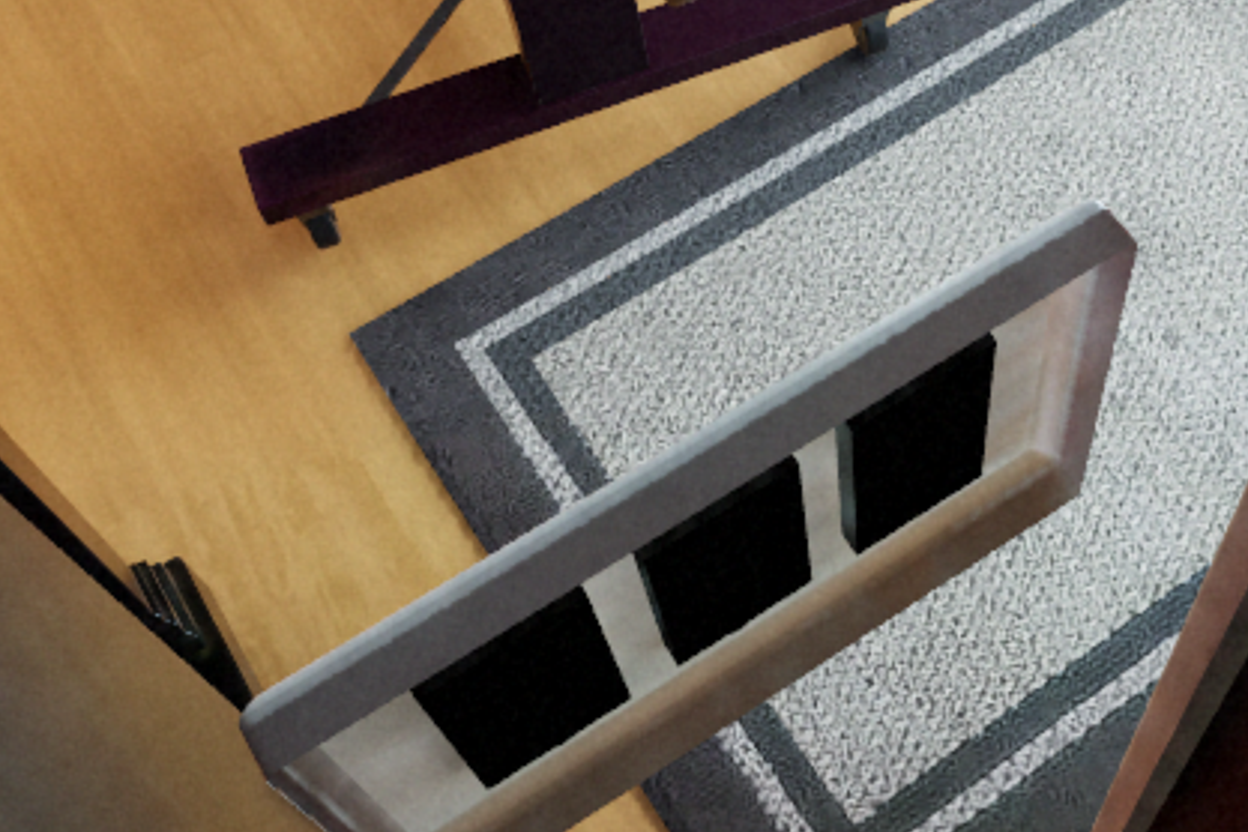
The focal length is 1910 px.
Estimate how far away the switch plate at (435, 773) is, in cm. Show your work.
Physical size ≈ 18.3 cm
Edges: (317, 823), (1116, 341)
Size in pixels = √((1116 − 317)² + (823 − 341)²) = 933 px
Distance = focal length × physical size ÷ size in pixels = 1910 × 18.3 ÷ 933 = 37.5 cm
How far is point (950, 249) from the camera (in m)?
1.739
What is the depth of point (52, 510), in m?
1.204
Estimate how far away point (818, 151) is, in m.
1.788
